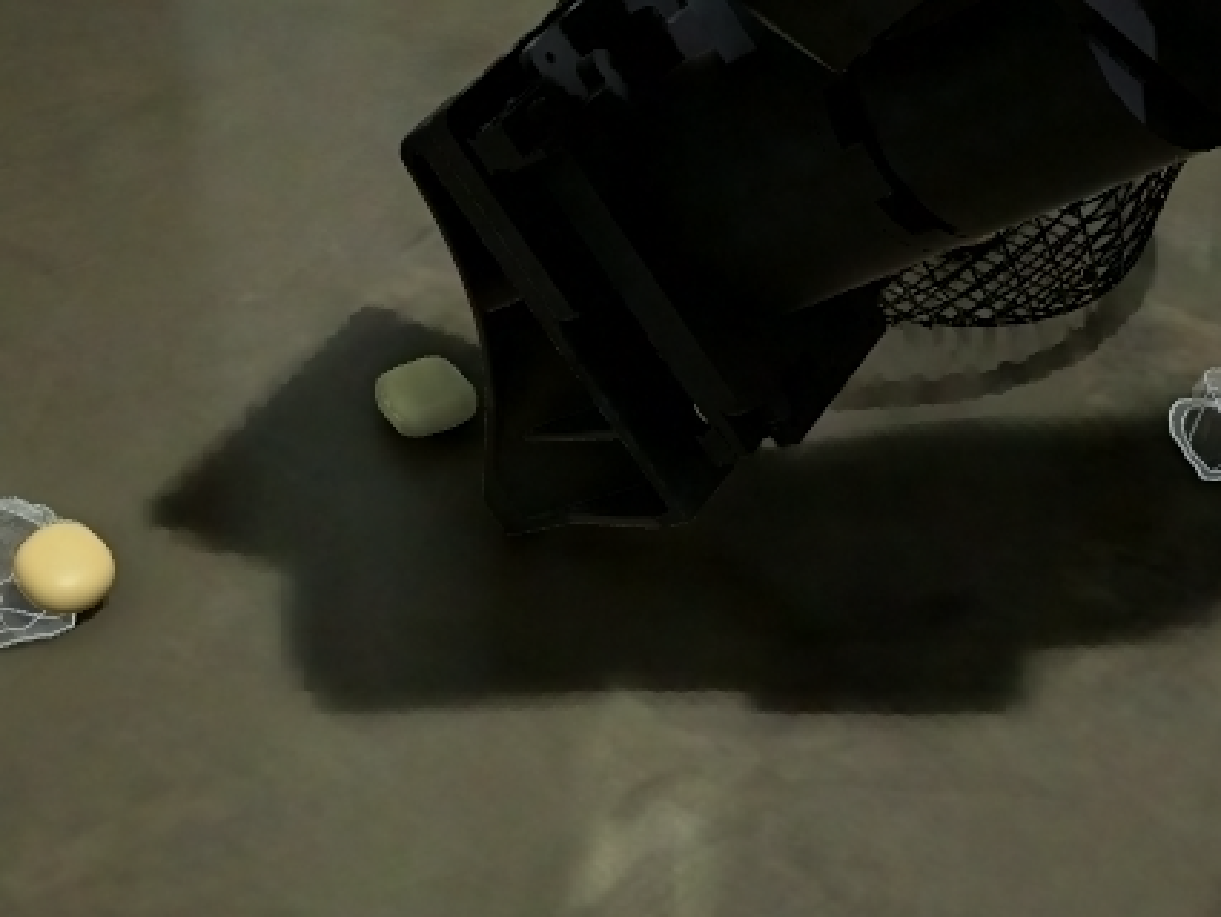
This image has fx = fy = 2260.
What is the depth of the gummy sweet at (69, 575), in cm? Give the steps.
Real size ≈ 2.3 cm
Endpoints: (30, 536), (97, 602)
Size in pixels = √((97 - 30)² + (602 - 536)²) = 94 px
Depth = focal length · real size / size in pixels = 2260 · 2.3 / 94 = 55.3 cm
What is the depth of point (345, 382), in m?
0.595
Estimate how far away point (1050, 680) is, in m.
0.513
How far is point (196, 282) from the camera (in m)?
0.629
